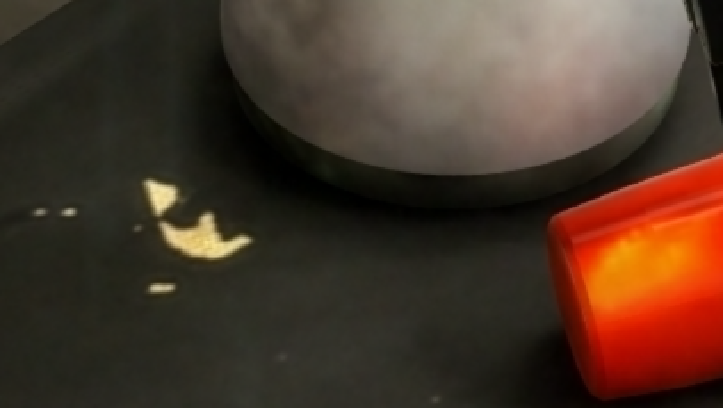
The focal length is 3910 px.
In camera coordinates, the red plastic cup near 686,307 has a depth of 1.028 m.
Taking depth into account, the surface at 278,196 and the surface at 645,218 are 0.133 m apart.
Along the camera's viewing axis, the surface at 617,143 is 1.116 m out.
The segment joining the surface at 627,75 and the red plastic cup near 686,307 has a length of 0.099 m.
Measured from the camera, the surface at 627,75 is 1.103 m away.
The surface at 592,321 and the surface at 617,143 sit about 0.101 m from each other.
